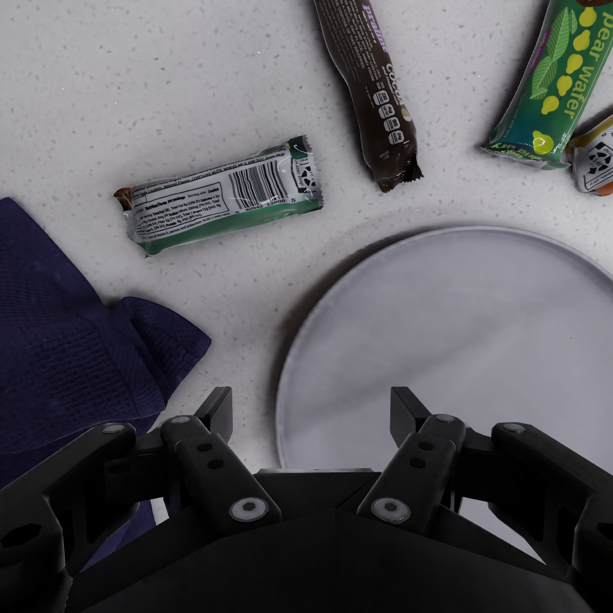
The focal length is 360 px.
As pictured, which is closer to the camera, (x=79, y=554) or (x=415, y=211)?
(x=79, y=554)

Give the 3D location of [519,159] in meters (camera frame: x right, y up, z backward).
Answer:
(0.139, 0.096, -0.237)

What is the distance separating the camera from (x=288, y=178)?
0.744 feet

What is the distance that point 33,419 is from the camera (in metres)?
0.201

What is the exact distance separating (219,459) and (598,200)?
294mm

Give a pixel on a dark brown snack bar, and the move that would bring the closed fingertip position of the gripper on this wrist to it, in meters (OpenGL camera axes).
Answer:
(381,134), offset (0.043, 0.149, -0.054)

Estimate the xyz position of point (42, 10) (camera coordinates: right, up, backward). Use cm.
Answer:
(-17.4, 19.5, -24.0)

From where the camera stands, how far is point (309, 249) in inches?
9.96

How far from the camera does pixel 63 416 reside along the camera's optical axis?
0.683 feet

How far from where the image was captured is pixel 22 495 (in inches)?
3.00

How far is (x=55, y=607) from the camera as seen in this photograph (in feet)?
0.199

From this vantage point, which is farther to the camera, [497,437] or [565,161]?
[565,161]

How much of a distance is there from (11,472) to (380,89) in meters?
0.354

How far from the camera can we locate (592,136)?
0.226m

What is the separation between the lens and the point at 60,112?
246 millimetres

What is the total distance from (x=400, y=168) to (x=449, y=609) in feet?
0.772

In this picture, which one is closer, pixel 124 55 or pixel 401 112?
pixel 401 112

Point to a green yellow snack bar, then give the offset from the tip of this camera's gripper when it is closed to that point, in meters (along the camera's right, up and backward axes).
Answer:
(576,33), offset (0.159, 0.208, -0.050)

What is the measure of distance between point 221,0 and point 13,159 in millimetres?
177
